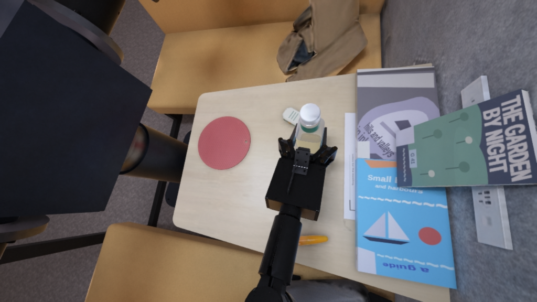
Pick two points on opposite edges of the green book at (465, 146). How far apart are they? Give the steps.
Actual size ≈ 14.0 cm
Edges: (465, 107), (467, 186)
Size in the image = √((467 - 465)² + (186 - 107)²) = 79 px
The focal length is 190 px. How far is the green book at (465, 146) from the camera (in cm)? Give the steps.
Depth = focal length × actual size / size in the image = 190 × 14.0 / 79 = 33.7 cm
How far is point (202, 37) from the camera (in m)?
1.150
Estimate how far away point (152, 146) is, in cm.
51.4
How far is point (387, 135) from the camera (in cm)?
47.6
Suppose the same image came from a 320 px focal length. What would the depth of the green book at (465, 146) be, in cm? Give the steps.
Depth = focal length × actual size / size in the image = 320 × 14.0 / 79 = 56.7 cm
